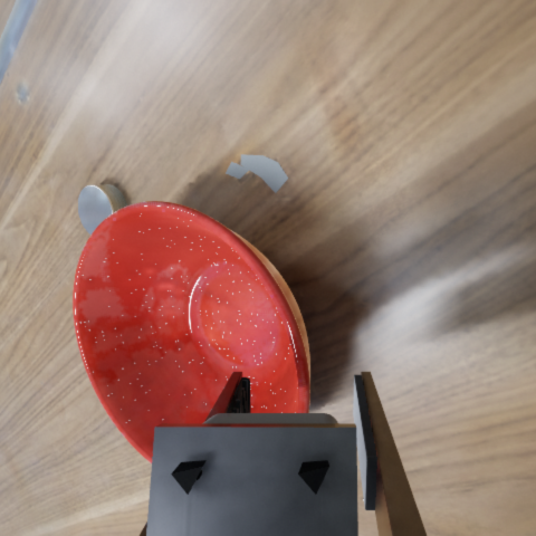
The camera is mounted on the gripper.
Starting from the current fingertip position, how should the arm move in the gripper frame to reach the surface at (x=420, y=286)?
5.8cm to the right, 3.5cm up, 4.1cm forward.
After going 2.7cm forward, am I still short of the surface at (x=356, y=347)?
Yes.
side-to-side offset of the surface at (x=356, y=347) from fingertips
2.8cm to the right.
